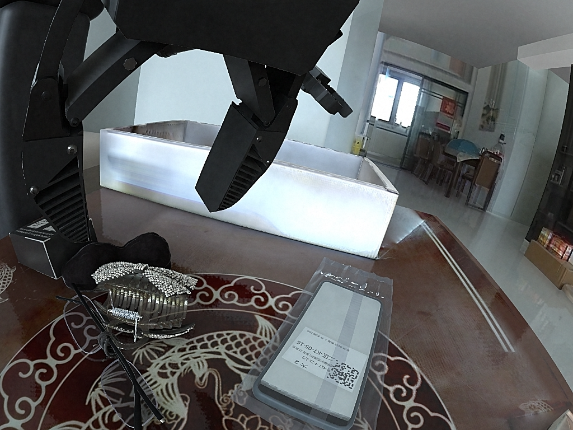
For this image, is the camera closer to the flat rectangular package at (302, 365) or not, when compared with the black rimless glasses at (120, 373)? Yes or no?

No.

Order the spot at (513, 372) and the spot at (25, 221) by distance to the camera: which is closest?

The spot at (513, 372).

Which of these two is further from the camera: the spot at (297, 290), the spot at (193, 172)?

The spot at (193, 172).

